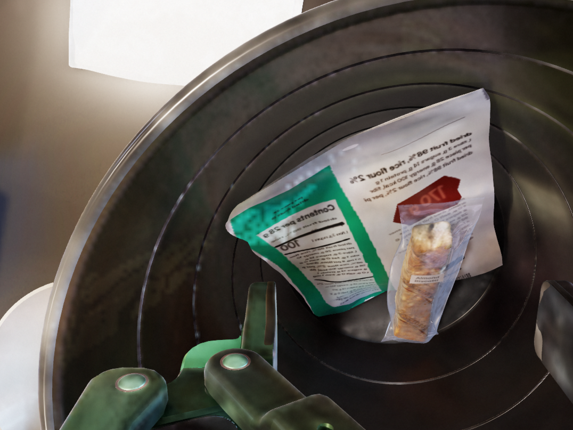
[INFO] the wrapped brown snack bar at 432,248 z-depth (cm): 35.9
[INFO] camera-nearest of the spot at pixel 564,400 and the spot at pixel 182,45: spot at pixel 564,400
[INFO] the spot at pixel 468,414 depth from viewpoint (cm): 38.2
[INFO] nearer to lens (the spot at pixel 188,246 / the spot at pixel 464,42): spot at pixel 464,42
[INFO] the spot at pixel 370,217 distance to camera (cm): 35.7
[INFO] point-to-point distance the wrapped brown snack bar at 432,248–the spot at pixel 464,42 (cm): 16.2
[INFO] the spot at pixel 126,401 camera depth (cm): 10.4
